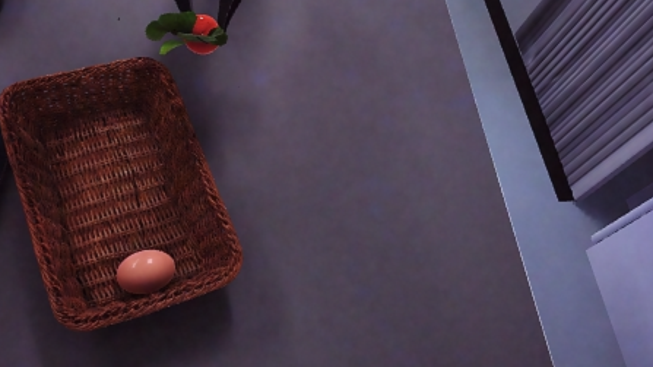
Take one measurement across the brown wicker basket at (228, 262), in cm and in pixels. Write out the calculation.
Actual span: about 19.7 cm
Edge pixels: (24, 215), (207, 161)
Apparent span = sqrt((207 - 24)^2 + (215 - 161)^2) = 191 px
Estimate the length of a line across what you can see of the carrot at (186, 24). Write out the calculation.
Actual span: about 3.3 cm
Edge pixels: (186, 12), (186, 44)
Apparent span = 44 - 12 = 32 px
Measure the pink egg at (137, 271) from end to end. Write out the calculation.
Actual span: about 5.9 cm
Edge pixels: (116, 271), (174, 271)
Apparent span = 174 - 116 = 58 px
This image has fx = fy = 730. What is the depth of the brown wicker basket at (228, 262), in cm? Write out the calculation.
Distance from the camera = focal length * actual span / apparent span = 730 * 19.7 / 191 = 75.3 cm
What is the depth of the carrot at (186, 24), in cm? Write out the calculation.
Distance from the camera = focal length * actual span / apparent span = 730 * 3.3 / 32 = 75.3 cm
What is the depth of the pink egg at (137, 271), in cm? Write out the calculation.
Distance from the camera = focal length * actual span / apparent span = 730 * 5.9 / 58 = 74.3 cm
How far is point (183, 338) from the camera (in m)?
0.767
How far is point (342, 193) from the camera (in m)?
0.907
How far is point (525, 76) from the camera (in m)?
2.134
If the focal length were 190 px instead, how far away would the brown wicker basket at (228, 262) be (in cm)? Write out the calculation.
Distance from the camera = focal length * actual span / apparent span = 190 * 19.7 / 191 = 19.6 cm
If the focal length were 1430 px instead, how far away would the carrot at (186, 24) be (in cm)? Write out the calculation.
Distance from the camera = focal length * actual span / apparent span = 1430 * 3.3 / 32 = 147.5 cm
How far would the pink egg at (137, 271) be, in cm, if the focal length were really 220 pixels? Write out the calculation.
Distance from the camera = focal length * actual span / apparent span = 220 * 5.9 / 58 = 22.4 cm
